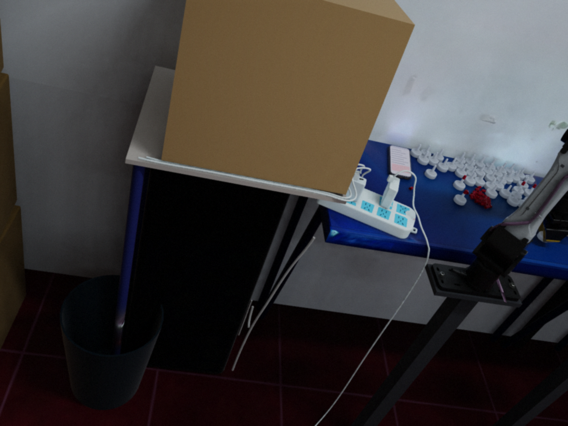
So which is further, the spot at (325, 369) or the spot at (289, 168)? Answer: The spot at (325, 369).
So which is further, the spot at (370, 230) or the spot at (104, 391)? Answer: The spot at (104, 391).
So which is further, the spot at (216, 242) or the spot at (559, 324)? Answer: The spot at (559, 324).
